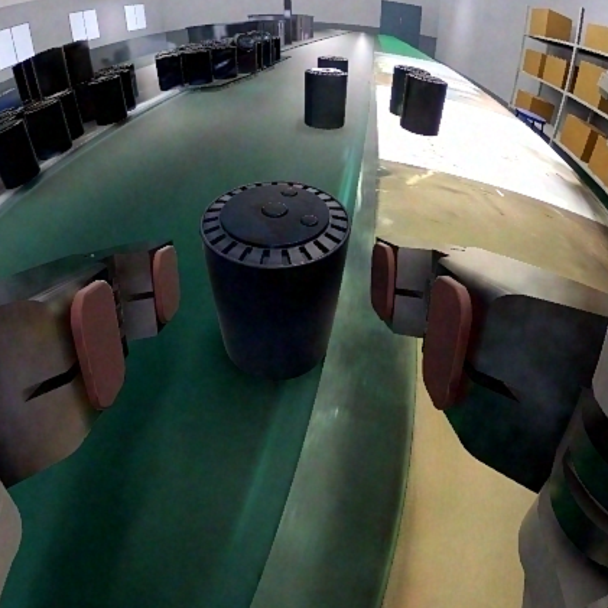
| the black cylinder at x=262, y=272 maximum length | 9.6 cm |
| the black cylinder at x=262, y=272 - width | 5.4 cm |
| the black cylinder at x=262, y=272 depth estimate | 10.9 cm |
